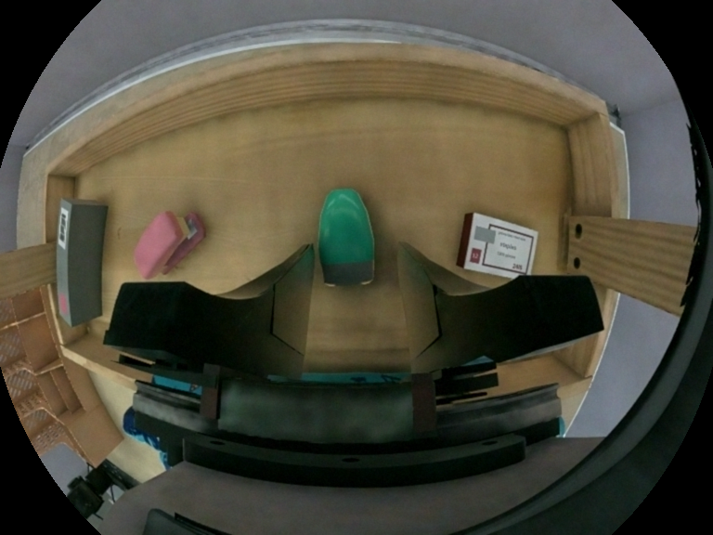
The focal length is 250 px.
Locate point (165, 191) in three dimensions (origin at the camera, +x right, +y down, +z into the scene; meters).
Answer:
(-0.160, -0.064, 0.166)

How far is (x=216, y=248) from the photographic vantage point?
0.171 meters

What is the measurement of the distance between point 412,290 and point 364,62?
0.410 feet

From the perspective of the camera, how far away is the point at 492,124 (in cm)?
15.1

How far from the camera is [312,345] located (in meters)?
0.180

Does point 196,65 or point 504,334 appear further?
point 196,65

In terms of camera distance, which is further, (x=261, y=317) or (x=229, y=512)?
(x=261, y=317)

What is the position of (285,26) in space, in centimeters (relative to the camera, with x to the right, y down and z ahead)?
(-6.8, -22.9, 15.8)

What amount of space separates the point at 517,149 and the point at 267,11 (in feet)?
0.823

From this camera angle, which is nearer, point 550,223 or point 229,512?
point 229,512

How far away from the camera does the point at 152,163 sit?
16.2cm

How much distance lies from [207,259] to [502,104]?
0.251 metres

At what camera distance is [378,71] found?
11.8 cm

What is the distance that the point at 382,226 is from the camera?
166mm

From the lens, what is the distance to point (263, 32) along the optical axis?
0.540 ft

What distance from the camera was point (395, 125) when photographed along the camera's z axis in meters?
0.155

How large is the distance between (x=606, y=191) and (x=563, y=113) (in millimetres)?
68
